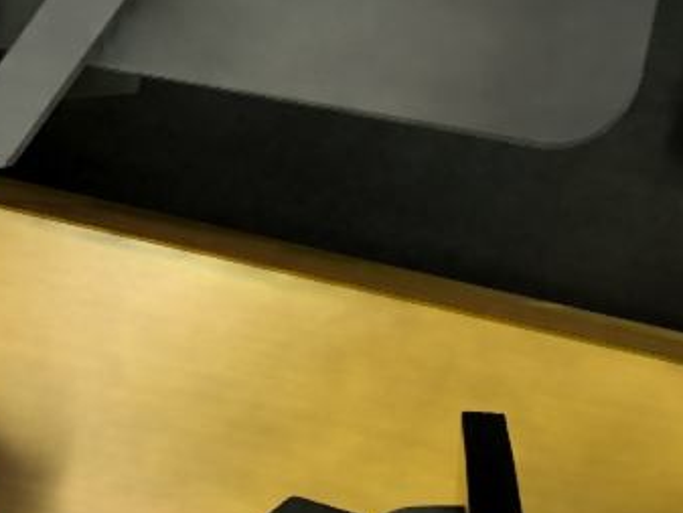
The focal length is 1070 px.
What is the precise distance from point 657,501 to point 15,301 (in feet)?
0.607

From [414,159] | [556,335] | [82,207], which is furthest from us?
[414,159]

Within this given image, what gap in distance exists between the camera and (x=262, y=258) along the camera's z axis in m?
0.294

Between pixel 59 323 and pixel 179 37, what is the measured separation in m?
0.085

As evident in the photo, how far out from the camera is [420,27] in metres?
0.270

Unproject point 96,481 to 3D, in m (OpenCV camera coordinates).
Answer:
(-0.070, 0.064, 0.304)

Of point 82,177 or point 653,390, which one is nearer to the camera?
point 653,390

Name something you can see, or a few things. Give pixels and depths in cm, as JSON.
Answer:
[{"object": "flat grey bar", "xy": [35, 67], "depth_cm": 27.2}]

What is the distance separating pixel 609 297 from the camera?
1.019m

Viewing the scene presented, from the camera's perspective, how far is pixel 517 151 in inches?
39.45

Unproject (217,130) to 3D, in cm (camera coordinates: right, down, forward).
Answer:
(-11.8, -12.0, 102.5)

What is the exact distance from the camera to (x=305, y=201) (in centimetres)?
103.0

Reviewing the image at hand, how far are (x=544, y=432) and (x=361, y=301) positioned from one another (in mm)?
62

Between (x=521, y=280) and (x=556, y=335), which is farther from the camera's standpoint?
(x=521, y=280)

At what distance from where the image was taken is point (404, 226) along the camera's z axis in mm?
1025

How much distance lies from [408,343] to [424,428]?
2.5 cm

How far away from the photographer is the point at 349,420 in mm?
293

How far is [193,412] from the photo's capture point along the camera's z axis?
11.70 inches
